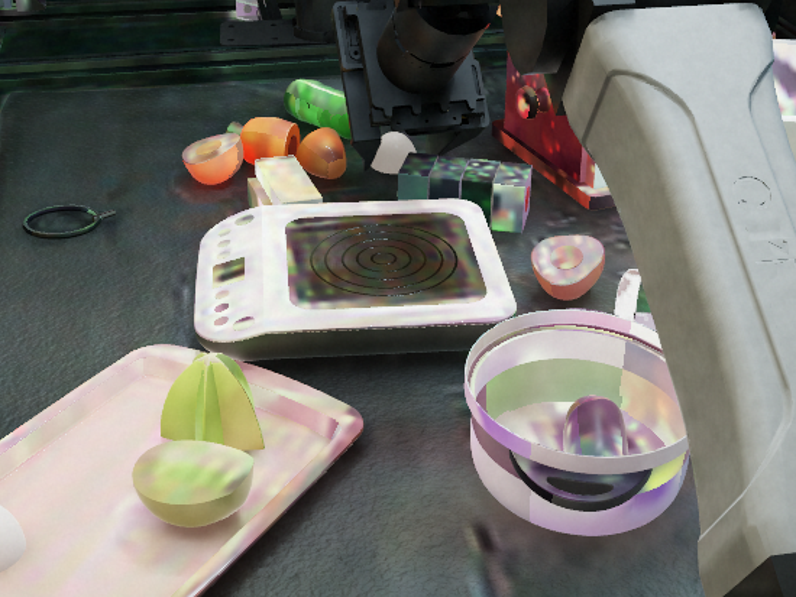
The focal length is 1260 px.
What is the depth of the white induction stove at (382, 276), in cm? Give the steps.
Physical size ~ 18.3 cm
Endpoints: (195, 286), (503, 271)
Size in the image = sqrt((503 - 195)**2 + (286 - 271)**2) = 308 px
Depth = focal length * physical size / size in the image = 1260 * 18.3 / 308 = 74.9 cm
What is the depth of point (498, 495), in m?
0.595
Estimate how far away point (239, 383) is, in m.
0.625
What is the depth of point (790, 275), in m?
0.383
